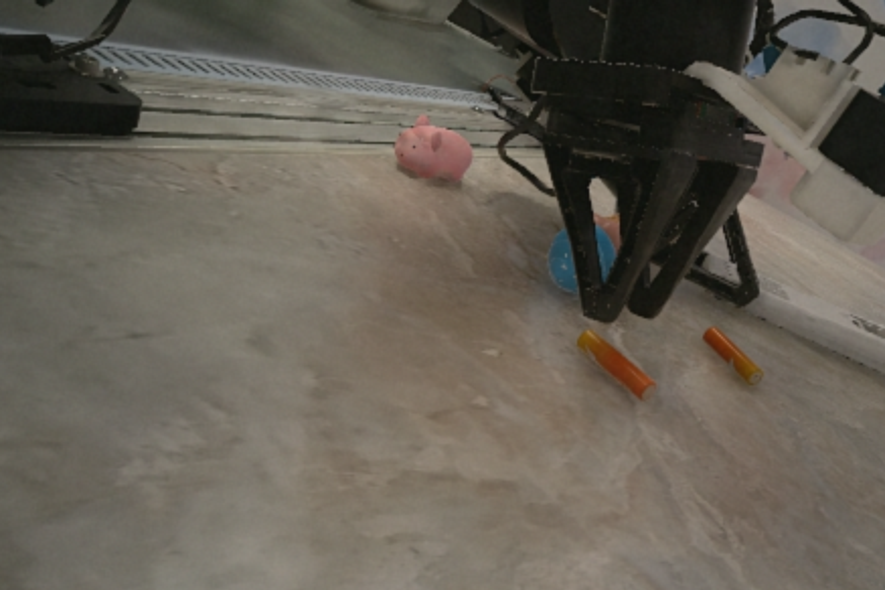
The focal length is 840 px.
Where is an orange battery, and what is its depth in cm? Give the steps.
Location: (632, 382)
Edge pixels: (581, 336), (651, 394)
Size in the image = √((651 - 581)² + (394 - 336)²) = 91 px
Real size ≈ 4.3 cm
Distance from the camera = focal length · real size / size in the image = 840 · 4.3 / 91 = 39.7 cm
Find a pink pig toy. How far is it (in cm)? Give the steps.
Location: (448, 157)
Edge pixels: (401, 133), (465, 170)
Size in the image = √((465 - 401)² + (170 - 133)²) = 74 px
Real size ≈ 4.4 cm
Distance from the camera = focal length · real size / size in the image = 840 · 4.4 / 74 = 49.9 cm
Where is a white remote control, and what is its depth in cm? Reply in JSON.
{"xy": [845, 337], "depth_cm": 55.3}
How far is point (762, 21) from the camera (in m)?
0.520
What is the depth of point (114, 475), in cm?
20.5
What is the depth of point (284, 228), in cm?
36.9
